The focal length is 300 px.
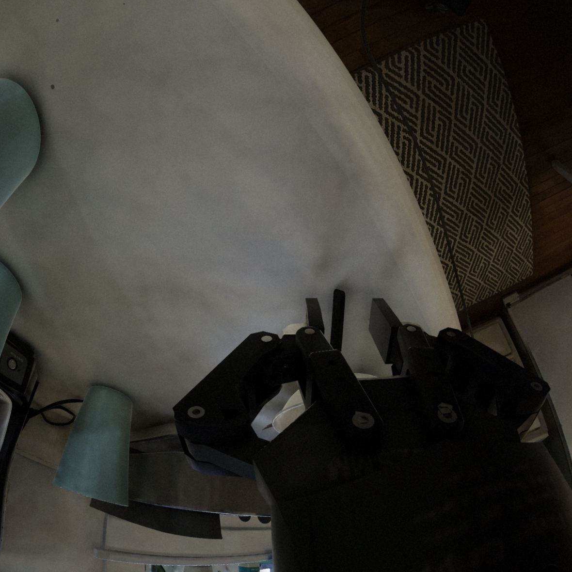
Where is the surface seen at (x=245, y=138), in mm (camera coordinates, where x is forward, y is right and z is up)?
(112, -17, 61)

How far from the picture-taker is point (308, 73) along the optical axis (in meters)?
0.093

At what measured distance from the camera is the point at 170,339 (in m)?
0.213

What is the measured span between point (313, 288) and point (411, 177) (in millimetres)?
1067

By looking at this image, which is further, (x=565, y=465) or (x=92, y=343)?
(x=565, y=465)

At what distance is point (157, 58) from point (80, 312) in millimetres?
186

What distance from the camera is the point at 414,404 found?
0.276 feet

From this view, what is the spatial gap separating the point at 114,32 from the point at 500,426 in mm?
196

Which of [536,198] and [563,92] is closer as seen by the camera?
[563,92]

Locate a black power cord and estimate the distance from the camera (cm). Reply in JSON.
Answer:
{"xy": [36, 413], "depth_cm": 29.1}

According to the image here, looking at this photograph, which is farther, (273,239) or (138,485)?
(138,485)

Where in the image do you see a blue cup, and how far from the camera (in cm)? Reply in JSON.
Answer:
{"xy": [104, 466], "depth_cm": 22.2}

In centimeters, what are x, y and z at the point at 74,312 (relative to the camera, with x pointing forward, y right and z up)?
(19.1, -16.5, -1.9)

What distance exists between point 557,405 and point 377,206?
1654 mm

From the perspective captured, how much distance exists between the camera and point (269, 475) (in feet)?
0.209

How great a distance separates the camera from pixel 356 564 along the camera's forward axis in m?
0.029

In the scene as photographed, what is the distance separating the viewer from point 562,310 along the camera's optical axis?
117.4cm

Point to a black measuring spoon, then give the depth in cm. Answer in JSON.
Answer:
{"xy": [340, 299], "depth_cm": 17.0}

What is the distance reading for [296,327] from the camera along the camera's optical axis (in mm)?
141

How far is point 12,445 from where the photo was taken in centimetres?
22.9
